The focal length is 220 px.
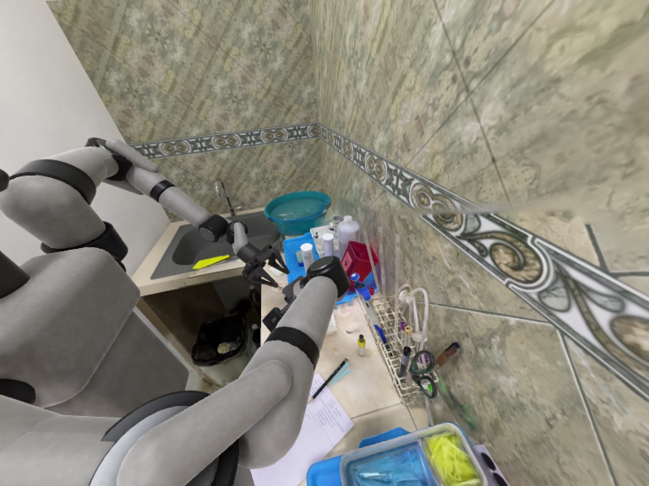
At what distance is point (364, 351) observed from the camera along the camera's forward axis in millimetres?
590

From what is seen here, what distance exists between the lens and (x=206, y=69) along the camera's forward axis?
1.000 meters

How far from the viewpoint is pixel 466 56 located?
28.3 cm

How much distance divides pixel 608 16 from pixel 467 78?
0.133 metres

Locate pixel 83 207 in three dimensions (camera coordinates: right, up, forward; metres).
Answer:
(-0.395, 0.059, 0.354)

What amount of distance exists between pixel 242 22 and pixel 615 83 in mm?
1282

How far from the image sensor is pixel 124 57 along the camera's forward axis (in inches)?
36.33

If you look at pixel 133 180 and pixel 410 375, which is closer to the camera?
pixel 410 375

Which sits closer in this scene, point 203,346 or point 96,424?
point 96,424

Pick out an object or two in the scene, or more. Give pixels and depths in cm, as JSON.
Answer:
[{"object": "teal plastic basin", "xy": [308, 213], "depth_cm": 112.2}, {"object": "micropipette", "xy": [366, 304], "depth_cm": 48.7}]

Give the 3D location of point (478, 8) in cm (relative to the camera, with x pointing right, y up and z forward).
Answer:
(18.2, 27.8, 25.6)

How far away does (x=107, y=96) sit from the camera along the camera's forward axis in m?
0.977

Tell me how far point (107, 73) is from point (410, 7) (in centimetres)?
127.1

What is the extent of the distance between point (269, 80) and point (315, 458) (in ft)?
4.652

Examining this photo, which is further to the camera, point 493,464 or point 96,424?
point 493,464

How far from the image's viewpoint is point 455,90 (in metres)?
0.308

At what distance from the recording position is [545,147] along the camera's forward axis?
21.9cm

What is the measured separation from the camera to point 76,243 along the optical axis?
36.4 centimetres
